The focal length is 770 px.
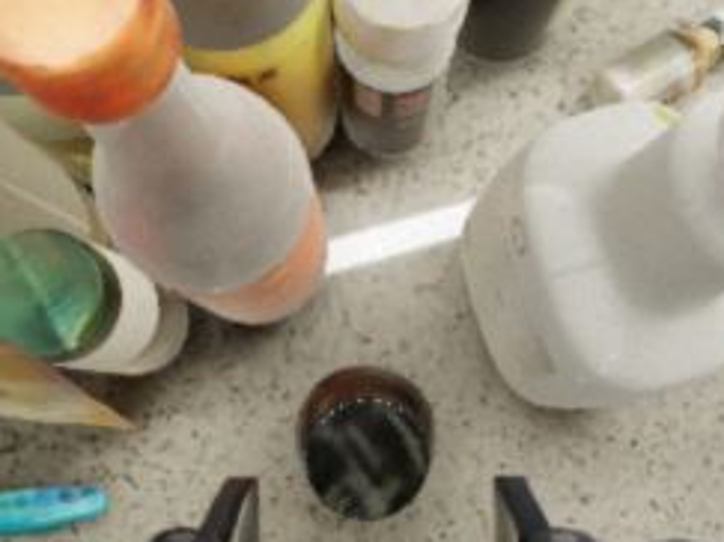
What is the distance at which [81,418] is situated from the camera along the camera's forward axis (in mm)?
318

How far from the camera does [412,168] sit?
0.374 meters

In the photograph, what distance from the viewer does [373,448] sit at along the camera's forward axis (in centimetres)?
20.0

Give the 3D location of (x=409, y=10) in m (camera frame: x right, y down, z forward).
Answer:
(0.015, -0.081, 0.245)

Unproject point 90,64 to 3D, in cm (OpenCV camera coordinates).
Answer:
(-4.2, -3.2, 12.4)

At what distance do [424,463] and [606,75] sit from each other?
0.226 m

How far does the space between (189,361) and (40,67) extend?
249 mm

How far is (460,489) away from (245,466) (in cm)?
9.9

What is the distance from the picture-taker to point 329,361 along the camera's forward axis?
35.9 cm

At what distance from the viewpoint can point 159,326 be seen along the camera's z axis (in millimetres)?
309

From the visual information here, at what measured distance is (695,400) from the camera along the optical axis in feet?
1.171

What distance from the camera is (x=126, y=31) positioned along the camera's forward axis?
0.124 m

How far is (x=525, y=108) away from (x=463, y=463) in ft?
0.566

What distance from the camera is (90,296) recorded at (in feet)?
0.816
